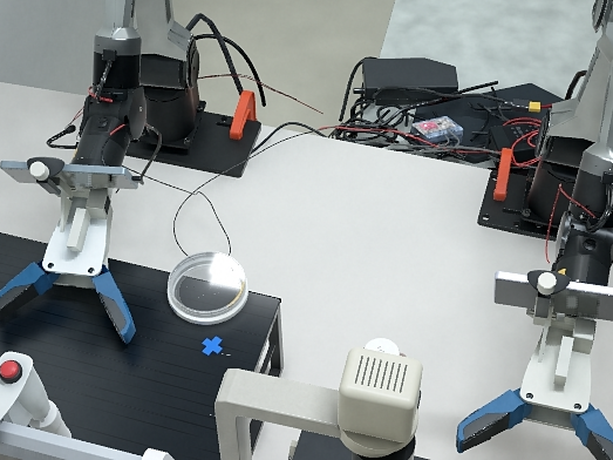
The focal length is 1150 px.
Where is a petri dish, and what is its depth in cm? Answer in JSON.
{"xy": [230, 313], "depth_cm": 130.4}
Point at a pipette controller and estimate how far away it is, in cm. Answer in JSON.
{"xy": [25, 392], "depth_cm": 96.3}
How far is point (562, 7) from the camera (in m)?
1.957
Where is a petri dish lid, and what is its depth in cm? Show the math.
Pixel: (189, 291)
Endpoints: (167, 284), (246, 284)
Apparent size = 246 - 167 = 79 px
Real size ≈ 9.0 cm
Depth = focal length · real size / apparent size = 1150 · 9.0 / 79 = 131.0 cm
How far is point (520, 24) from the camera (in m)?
1.933
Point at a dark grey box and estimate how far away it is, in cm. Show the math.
Pixel: (417, 78)
Endpoints: (363, 79), (457, 76)
Apparent size = √((457 - 363)² + (79 - 76)²) = 94 px
Real size ≈ 14.6 cm
Depth = focal length · real size / apparent size = 1150 · 14.6 / 94 = 178.6 cm
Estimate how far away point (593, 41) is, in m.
1.899
